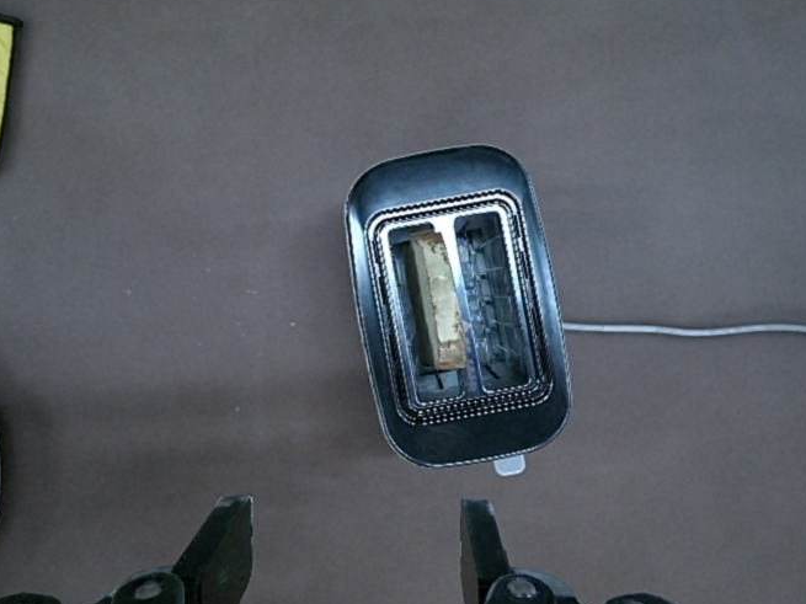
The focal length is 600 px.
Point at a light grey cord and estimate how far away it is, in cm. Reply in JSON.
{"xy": [773, 326], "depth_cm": 62.9}
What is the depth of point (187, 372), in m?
0.646
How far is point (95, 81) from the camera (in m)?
0.655
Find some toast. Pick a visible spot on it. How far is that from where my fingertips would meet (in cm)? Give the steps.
Where the fingertips would meet: at (362, 534), depth ≈ 15.5 cm
Toast: at (443, 337), depth ≈ 42.9 cm
Forward = object depth - fingertip depth = 42.9 - 15.5 = 27.4 cm
Right of the fingertips ≈ 3.8 cm
Down from the fingertips ≈ -2.3 cm
Total distance = √(forward² + right² + down²) = √(27.4² + 3.8² + (-2.3)²) = 27.8 cm
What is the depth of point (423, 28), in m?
0.655
